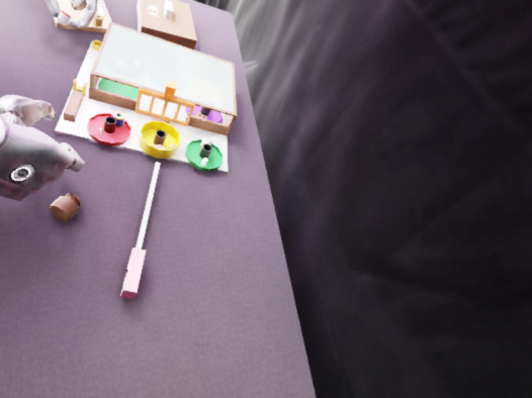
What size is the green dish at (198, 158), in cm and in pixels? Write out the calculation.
Physical size ≈ 7.7 cm
Edges: (185, 149), (222, 162)
Apparent size = √((222 - 185)² + (162 - 149)²) = 39 px
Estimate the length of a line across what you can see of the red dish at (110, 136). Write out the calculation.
Physical size ≈ 7.4 cm
Edges: (87, 125), (130, 133)
Apparent size = √((130 - 87)² + (133 - 125)²) = 44 px
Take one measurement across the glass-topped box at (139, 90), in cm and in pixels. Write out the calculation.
Physical size ≈ 32.0 cm
Edges: (77, 76), (236, 114)
Apparent size = √((236 - 77)² + (114 - 76)²) = 163 px
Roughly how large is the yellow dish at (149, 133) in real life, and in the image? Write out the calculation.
Physical size ≈ 8.2 cm
Edges: (139, 131), (178, 147)
Apparent size = √((178 - 139)² + (147 - 131)²) = 42 px
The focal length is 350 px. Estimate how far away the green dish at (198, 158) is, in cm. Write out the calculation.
Distance from the camera = focal length × physical size / apparent size = 350 × 7.7 / 39 = 69.1 cm
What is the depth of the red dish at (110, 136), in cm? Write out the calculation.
Distance from the camera = focal length × physical size / apparent size = 350 × 7.4 / 44 = 58.9 cm
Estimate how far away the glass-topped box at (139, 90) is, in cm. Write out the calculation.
Distance from the camera = focal length × physical size / apparent size = 350 × 32.0 / 163 = 68.7 cm
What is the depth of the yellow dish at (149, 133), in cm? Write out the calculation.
Distance from the camera = focal length × physical size / apparent size = 350 × 8.2 / 42 = 68.3 cm
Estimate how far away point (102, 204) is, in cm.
55.1
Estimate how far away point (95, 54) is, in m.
0.75
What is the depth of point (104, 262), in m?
0.50
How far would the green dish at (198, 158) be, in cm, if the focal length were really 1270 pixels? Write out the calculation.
Distance from the camera = focal length × physical size / apparent size = 1270 × 7.7 / 39 = 250.7 cm
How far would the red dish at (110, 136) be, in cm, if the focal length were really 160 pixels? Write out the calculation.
Distance from the camera = focal length × physical size / apparent size = 160 × 7.4 / 44 = 26.9 cm
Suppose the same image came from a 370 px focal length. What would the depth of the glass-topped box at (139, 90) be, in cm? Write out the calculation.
Distance from the camera = focal length × physical size / apparent size = 370 × 32.0 / 163 = 72.6 cm
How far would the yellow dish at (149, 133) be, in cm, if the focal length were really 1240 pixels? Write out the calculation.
Distance from the camera = focal length × physical size / apparent size = 1240 × 8.2 / 42 = 242.1 cm
